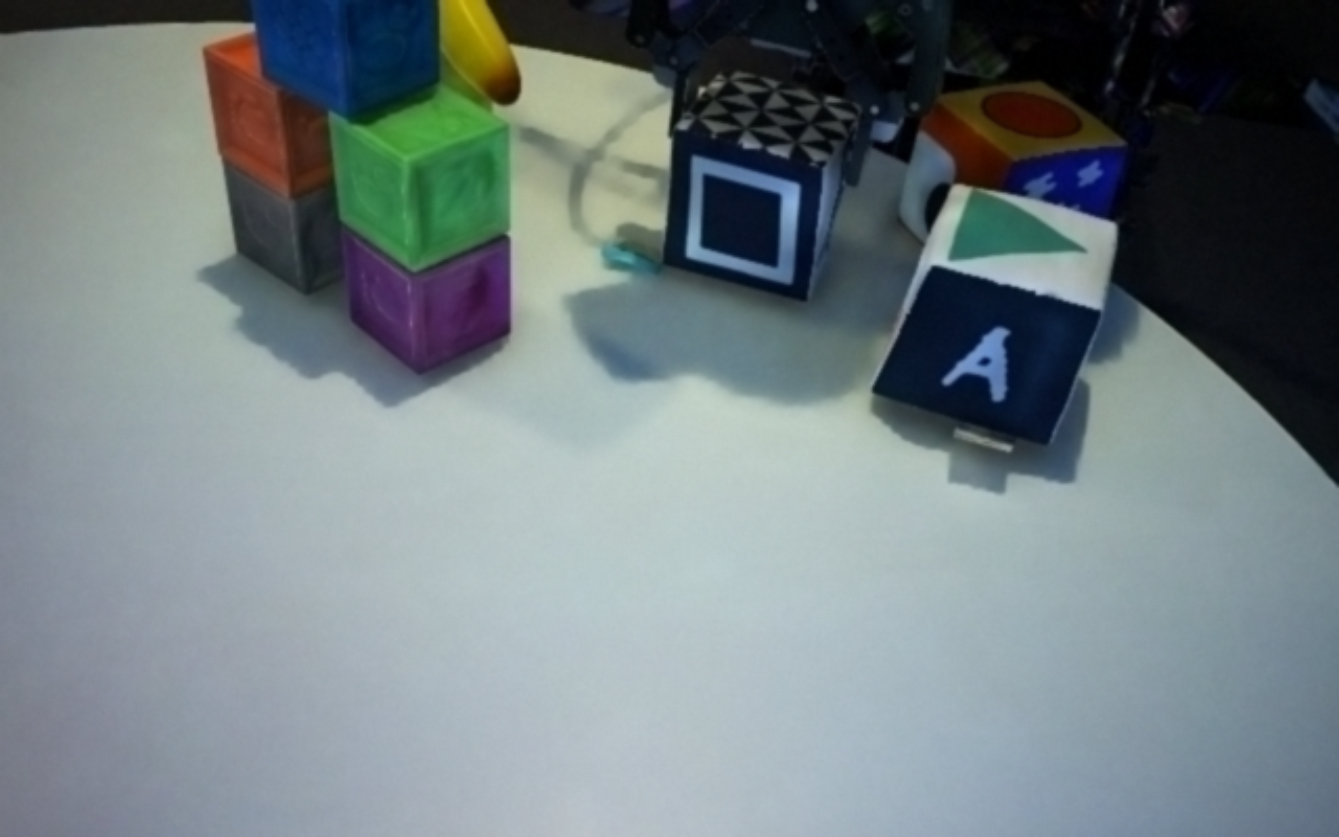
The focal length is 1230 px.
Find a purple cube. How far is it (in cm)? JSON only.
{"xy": [409, 329], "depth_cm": 54.7}
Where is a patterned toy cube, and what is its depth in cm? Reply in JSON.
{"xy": [990, 358], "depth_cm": 53.0}
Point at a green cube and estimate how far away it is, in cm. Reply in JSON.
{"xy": [448, 204], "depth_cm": 51.8}
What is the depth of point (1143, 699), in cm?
45.3
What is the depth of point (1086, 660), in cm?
46.5
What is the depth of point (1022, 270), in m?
0.515
